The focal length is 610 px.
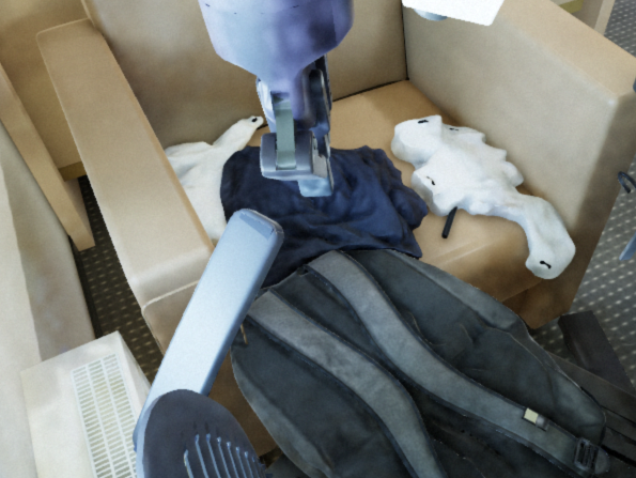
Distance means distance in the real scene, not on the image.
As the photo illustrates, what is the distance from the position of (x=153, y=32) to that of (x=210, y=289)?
66.4 centimetres

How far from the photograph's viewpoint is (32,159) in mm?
1322

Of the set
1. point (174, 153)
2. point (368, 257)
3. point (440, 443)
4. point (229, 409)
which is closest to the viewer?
point (440, 443)

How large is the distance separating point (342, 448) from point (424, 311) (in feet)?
0.697

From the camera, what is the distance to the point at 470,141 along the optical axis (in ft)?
3.591

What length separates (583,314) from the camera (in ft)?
4.089

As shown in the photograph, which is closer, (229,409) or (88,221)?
(229,409)

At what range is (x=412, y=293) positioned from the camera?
83.3 centimetres

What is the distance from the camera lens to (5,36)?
3.833 ft

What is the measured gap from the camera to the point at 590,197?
965mm

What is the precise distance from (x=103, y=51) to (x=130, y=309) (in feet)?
2.166

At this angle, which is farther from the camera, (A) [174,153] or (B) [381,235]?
(A) [174,153]

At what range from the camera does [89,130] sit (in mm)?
842

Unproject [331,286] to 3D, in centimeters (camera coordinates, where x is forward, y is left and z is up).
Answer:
(84.5, -1.9, -6.5)

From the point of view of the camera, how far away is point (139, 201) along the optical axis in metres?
0.742

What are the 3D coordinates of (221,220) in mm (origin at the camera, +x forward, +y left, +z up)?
(1012, 159, 30)

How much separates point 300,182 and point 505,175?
0.715 metres
